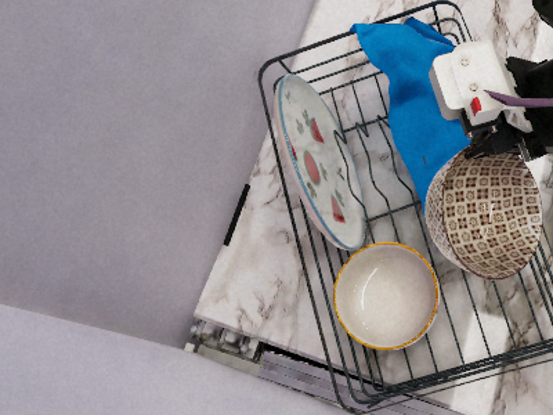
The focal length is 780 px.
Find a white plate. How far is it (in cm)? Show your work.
Location: (324, 159)
Edge pixels: (289, 74), (348, 250)
Span in pixels = sqrt((348 - 289)^2 + (250 - 74)^2) = 186 px
True span ≈ 20.4 cm
Distance from the camera = focal length * true span / span in pixels = 780 * 20.4 / 186 = 85.5 cm
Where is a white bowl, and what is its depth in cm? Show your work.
Location: (368, 306)
Edge pixels: (386, 242), (386, 349)
Span in pixels = 349 - 242 = 107 px
True span ≈ 11.4 cm
Distance from the camera = focal length * true span / span in pixels = 780 * 11.4 / 107 = 83.1 cm
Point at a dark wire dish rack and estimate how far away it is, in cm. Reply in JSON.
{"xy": [476, 364], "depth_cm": 84.9}
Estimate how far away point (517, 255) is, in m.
0.693
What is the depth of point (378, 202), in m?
0.954
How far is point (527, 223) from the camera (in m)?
0.708
